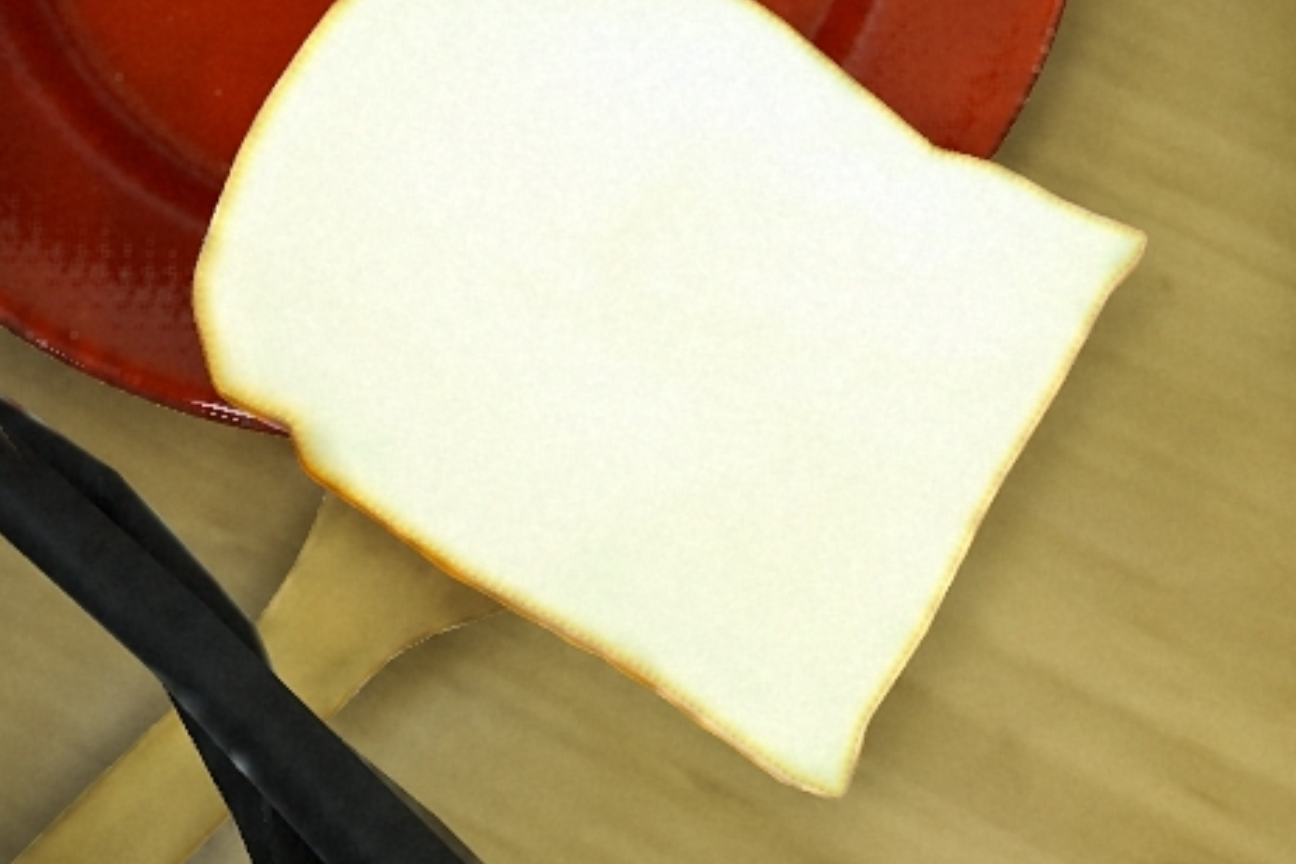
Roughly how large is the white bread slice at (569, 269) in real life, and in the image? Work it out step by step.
Physical span ≈ 13.1 cm
Opposite edges: (272, 90), (982, 518)
Apparent span = √((982 - 272)² + (518 - 90)²) = 829 px
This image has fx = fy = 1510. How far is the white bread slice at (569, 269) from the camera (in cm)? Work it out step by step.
Depth = focal length × physical span / apparent span = 1510 × 13.1 / 829 = 23.9 cm
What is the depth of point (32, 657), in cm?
27.0
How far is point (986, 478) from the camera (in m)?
0.24
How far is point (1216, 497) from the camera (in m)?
0.29
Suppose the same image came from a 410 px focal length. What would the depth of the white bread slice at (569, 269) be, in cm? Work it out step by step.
Depth = focal length × physical span / apparent span = 410 × 13.1 / 829 = 6.5 cm
